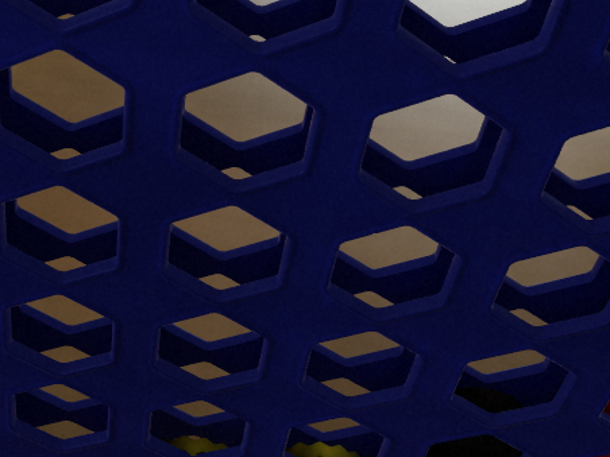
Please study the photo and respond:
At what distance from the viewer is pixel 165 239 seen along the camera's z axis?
205 millimetres

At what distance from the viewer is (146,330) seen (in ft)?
0.736

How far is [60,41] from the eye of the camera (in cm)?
17.3

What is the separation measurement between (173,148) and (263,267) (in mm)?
48

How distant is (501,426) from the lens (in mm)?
247

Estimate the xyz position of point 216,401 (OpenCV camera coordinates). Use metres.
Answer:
(-0.021, 0.042, 0.241)

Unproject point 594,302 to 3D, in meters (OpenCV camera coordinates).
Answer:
(0.064, 0.017, 0.236)

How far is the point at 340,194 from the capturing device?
19.8 centimetres

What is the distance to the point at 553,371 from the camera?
25.3 cm

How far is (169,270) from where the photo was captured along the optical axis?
0.213 m

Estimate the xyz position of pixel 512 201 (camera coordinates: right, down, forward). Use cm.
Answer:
(3.9, -0.5, 19.9)

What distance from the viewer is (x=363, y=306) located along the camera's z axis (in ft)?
0.725

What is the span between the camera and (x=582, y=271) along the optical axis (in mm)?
467
